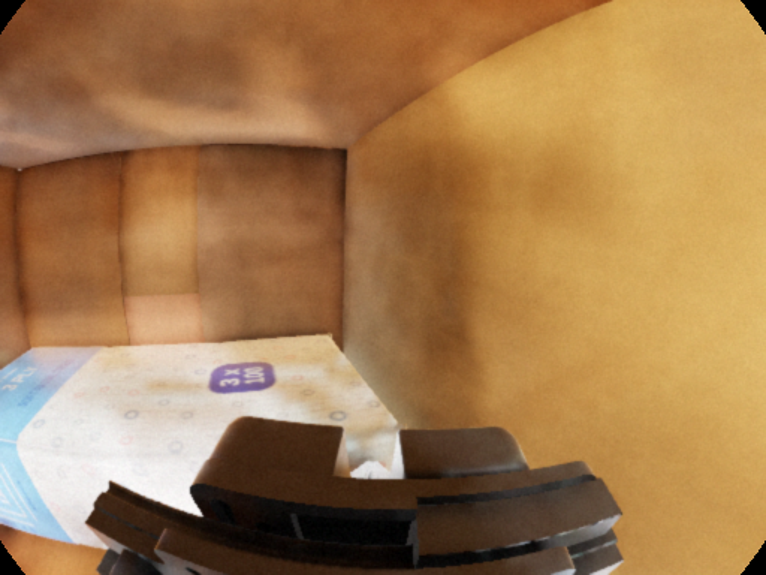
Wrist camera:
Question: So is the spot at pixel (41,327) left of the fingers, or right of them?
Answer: Left

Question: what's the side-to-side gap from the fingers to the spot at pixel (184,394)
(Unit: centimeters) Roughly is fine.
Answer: Left by 11 centimeters

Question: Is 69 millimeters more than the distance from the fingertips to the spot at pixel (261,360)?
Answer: No

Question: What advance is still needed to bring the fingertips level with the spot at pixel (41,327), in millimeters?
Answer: Around 41 millimeters

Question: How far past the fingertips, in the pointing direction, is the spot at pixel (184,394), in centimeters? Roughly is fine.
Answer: Around 2 centimeters

